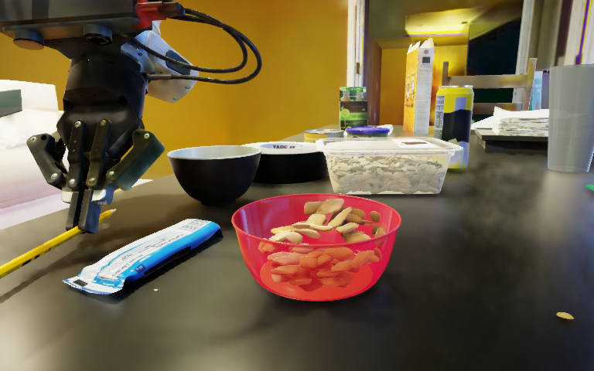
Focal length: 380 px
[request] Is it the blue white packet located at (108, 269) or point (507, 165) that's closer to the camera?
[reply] The blue white packet located at (108, 269) is in front.
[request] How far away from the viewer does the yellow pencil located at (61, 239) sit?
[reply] It's 315 millimetres away.
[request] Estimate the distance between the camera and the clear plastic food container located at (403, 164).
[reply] The clear plastic food container located at (403, 164) sits about 488 millimetres away.
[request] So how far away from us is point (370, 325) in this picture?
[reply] 217 millimetres or so.
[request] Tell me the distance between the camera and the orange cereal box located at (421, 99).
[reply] Close to 1288 millimetres.
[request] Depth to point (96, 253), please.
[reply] About 327 millimetres from the camera.
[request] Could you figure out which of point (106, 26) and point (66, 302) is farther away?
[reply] I think point (106, 26).
